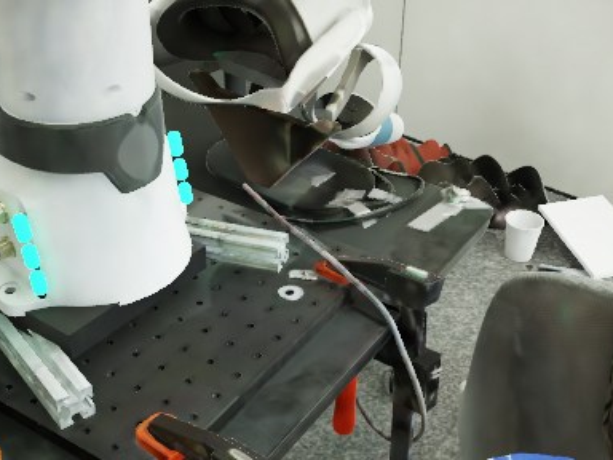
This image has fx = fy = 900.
Prompt: What's the depth of the clamp at <417, 285> in this frame? In inches, please. Roughly is fine.
Response: That's 27 inches.

Prompt: Which is farther from the spot the photo was taken from, pixel <77, 331> or the white box at <594, 232>?
Response: The white box at <594, 232> is further.

Prompt: depth check: pixel <366, 157> beyond pixel <280, 395>?
Response: Yes.

Prompt: Can you see whether pixel <308, 329> or pixel <184, 13> is farther from the camera?
Response: Pixel <184, 13>, it's more distant.

Prompt: Pixel <249, 56> further away than pixel <259, 428>?
Response: Yes.

